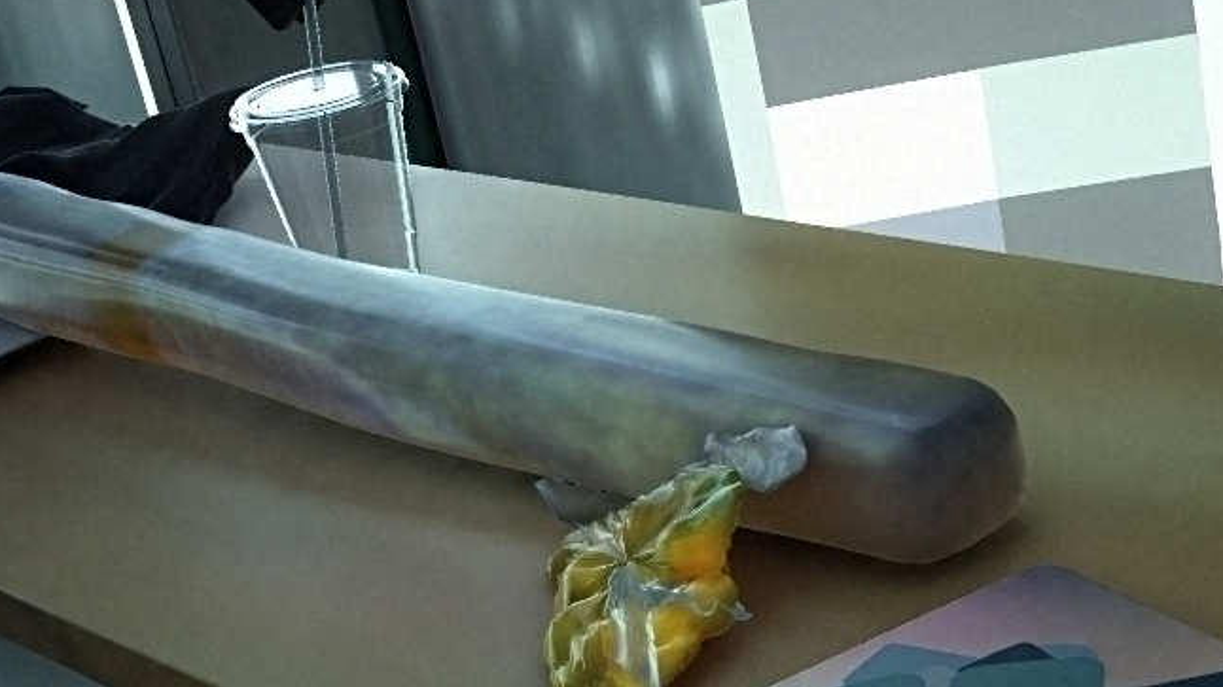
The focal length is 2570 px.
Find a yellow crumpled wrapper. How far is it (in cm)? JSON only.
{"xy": [638, 593], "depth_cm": 88.9}
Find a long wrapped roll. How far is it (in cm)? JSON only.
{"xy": [722, 398], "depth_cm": 97.0}
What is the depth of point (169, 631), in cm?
102.3
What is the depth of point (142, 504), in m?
1.155
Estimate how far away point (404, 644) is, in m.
0.969
